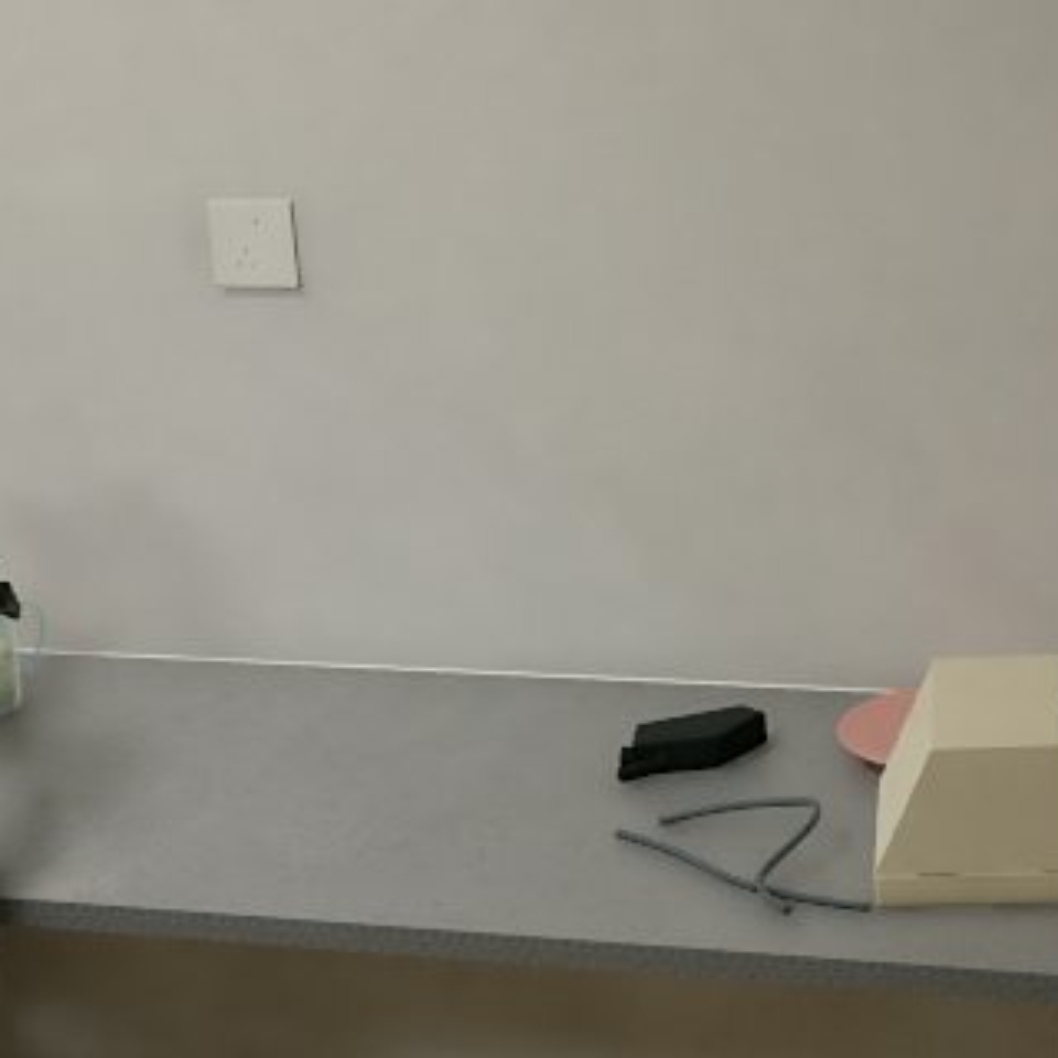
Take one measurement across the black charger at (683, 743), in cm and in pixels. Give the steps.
Physical size ≈ 14.1 cm
Edge pixels: (618, 755), (766, 730)
Size in the image = √((766 - 618)² + (755 - 730)²) = 150 px
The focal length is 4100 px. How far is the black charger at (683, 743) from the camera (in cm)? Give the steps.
Depth = focal length × physical size / size in the image = 4100 × 14.1 / 150 = 385.4 cm
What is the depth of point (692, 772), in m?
3.668
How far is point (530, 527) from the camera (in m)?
3.862
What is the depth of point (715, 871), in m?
3.447
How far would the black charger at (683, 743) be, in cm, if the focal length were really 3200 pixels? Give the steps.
Depth = focal length × physical size / size in the image = 3200 × 14.1 / 150 = 300.8 cm
